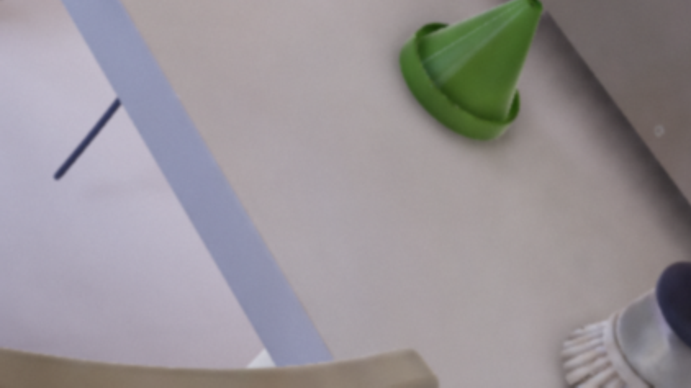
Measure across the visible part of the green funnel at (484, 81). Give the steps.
Actual span ≈ 6.1 cm
Edge pixels: (466, 19), (501, 134)
Span in pixels = √((501 − 466)² + (134 − 19)²) = 120 px
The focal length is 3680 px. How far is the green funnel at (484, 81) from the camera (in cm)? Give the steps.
Distance from the camera = focal length × actual span ÷ span in pixels = 3680 × 6.1 ÷ 120 = 187.1 cm
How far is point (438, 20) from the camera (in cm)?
190.7
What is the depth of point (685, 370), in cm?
174.6
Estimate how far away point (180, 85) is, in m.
1.73
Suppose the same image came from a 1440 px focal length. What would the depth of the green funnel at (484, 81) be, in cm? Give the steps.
Distance from the camera = focal length × actual span ÷ span in pixels = 1440 × 6.1 ÷ 120 = 73.2 cm
